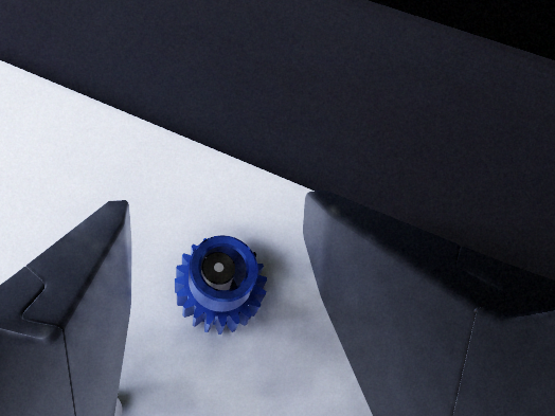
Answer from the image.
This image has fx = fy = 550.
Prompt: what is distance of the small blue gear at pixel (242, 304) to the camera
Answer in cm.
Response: 13.3 centimetres

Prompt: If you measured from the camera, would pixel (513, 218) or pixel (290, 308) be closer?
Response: pixel (290, 308)

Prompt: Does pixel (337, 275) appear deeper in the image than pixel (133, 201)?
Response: nope

